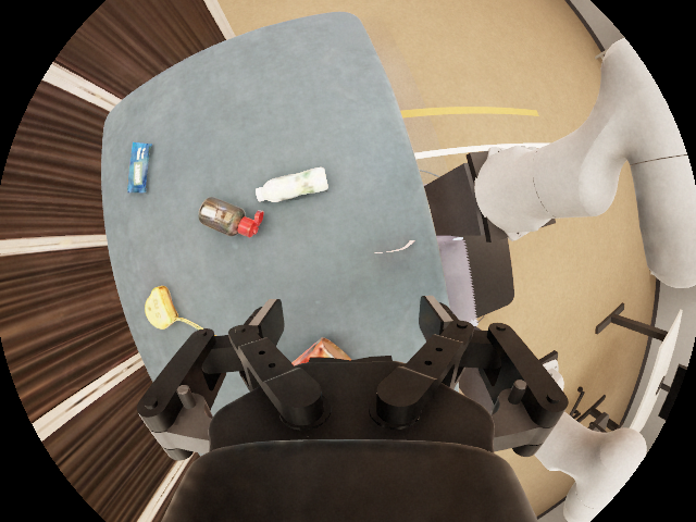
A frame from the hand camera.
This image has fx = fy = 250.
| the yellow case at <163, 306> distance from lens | 371 millimetres |
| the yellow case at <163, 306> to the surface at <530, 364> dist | 519 millimetres |
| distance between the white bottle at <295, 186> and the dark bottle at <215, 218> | 135 millimetres |
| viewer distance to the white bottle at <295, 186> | 356 millimetres |
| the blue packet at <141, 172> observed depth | 354 millimetres |
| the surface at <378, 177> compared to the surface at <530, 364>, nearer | The surface at <530, 364> |
